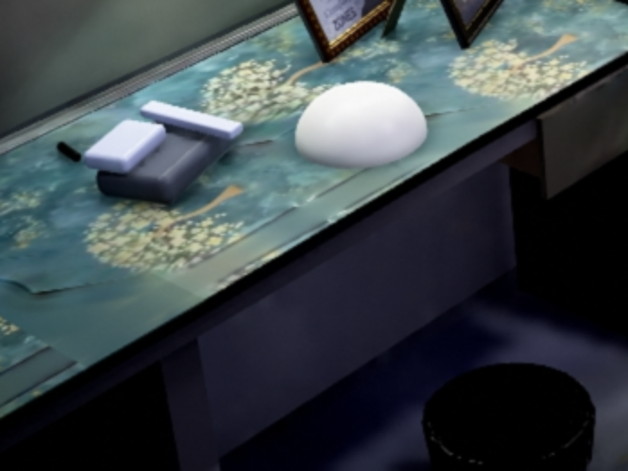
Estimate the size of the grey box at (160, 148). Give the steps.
Physical span ~ 17.6 cm
Opposite edges: (107, 195), (201, 113)
Span in the image = sqrt((201 - 107)**2 + (195 - 113)**2) = 125 px
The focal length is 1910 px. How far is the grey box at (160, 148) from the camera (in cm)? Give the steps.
Depth = focal length * physical span / span in the image = 1910 * 17.6 / 125 = 268.9 cm
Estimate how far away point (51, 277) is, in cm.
245.6
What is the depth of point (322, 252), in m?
2.56
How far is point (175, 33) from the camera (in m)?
2.99
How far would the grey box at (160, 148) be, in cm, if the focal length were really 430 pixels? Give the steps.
Depth = focal length * physical span / span in the image = 430 * 17.6 / 125 = 60.5 cm
